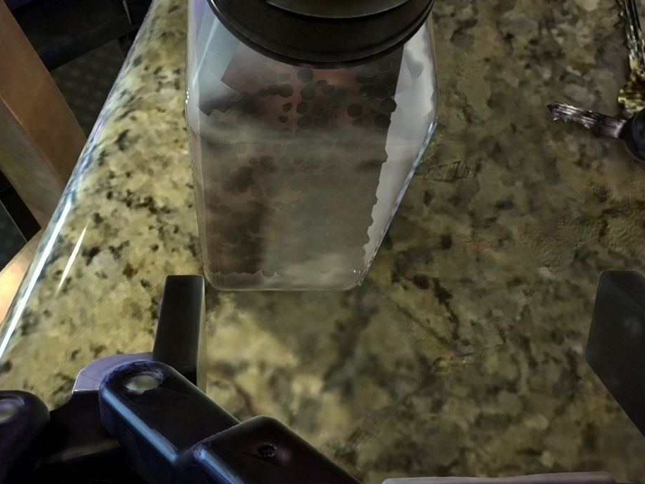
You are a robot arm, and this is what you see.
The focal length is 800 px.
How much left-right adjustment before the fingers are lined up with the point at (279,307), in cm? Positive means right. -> -2.0
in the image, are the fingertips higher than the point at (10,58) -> No.
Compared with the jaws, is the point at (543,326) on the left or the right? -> right
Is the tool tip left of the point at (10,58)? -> No.
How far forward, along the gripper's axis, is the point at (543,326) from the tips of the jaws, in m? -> 0.087
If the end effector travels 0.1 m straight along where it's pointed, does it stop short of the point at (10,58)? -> Yes.
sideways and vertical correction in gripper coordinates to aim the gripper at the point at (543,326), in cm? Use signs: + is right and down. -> [7.2, 5.8]
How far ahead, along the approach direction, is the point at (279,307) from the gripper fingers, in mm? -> 92
